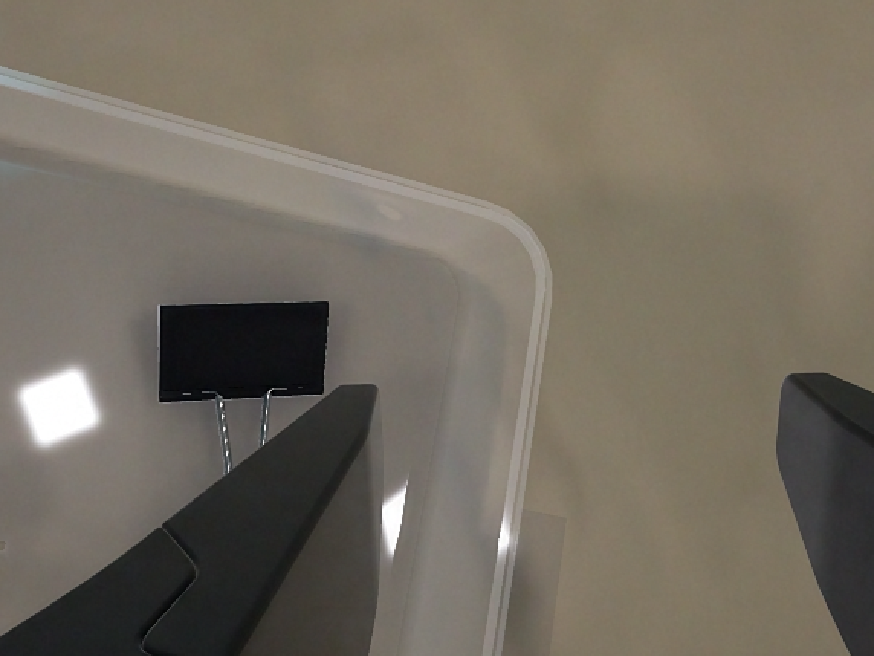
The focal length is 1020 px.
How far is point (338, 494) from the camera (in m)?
0.078
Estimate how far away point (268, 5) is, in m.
0.233
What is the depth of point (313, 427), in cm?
8.9
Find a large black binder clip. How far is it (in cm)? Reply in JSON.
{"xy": [275, 360], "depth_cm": 20.0}
